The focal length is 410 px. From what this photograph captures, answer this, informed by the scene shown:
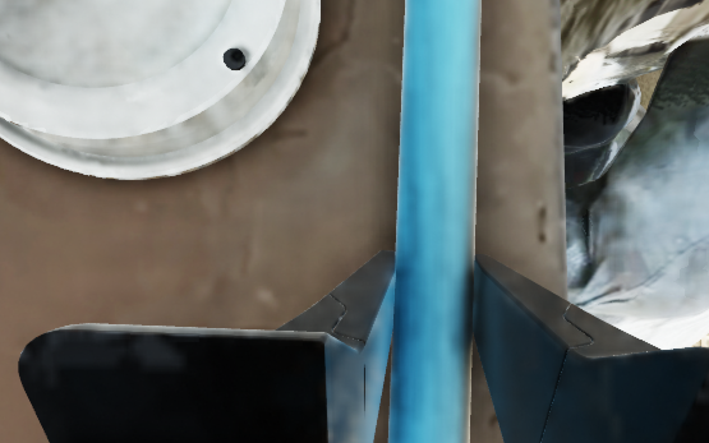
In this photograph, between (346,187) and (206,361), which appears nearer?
(206,361)

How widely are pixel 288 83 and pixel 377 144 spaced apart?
0.032m

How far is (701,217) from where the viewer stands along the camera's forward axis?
322mm

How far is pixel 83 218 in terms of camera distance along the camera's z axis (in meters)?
0.129

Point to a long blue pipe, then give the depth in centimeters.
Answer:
[446,161], 9.7 centimeters

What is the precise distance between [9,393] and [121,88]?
0.307ft

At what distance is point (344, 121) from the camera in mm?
132

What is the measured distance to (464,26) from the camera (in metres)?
0.102

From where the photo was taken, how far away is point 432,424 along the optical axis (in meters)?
0.089

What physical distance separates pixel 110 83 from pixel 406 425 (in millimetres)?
111

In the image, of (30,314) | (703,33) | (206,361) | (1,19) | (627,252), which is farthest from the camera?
(627,252)

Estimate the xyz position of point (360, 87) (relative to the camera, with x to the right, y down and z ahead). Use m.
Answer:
(0.003, -0.042, 0.133)

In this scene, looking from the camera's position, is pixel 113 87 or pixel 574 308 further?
pixel 113 87

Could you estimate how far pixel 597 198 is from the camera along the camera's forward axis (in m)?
0.430

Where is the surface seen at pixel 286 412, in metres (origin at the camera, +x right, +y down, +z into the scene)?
(-0.006, 0.019, 0.039)

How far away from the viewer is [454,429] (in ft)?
0.294

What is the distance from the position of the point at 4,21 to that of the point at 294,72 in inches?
2.62

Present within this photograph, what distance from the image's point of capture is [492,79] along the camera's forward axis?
5.27 inches
